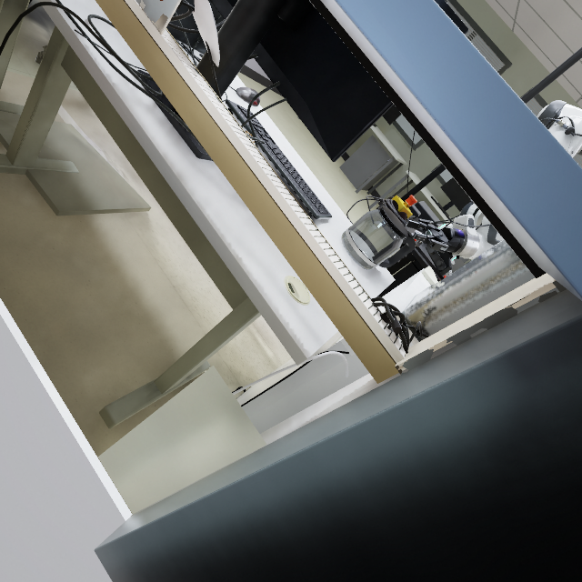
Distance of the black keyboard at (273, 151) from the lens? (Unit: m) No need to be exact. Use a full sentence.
Relative to the camera, the black keyboard at (273, 151) sits at a depth of 1.06 m.
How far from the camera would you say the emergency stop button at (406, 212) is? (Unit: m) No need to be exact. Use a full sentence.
The camera sees the emergency stop button at (406, 212) at a depth of 1.52 m.
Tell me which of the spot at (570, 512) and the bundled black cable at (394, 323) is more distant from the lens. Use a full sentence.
Between the spot at (570, 512) and the bundled black cable at (394, 323), the one lying at greater depth is the bundled black cable at (394, 323).
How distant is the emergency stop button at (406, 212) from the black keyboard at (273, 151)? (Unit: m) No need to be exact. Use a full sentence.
The black keyboard at (273, 151) and the emergency stop button at (406, 212) sit about 0.72 m from each other.
